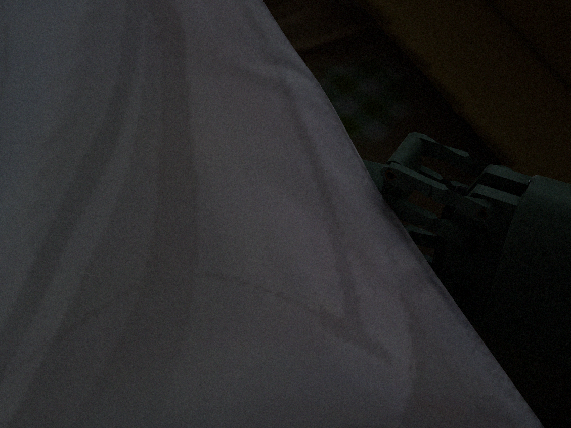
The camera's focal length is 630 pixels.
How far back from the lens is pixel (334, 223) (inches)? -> 10.7 in.
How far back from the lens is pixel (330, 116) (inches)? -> 13.7 in.
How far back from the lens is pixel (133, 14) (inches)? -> 15.4 in.
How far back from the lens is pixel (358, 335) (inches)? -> 9.3 in.
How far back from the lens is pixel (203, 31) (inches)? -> 14.5 in.
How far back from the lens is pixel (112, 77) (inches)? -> 13.6 in.
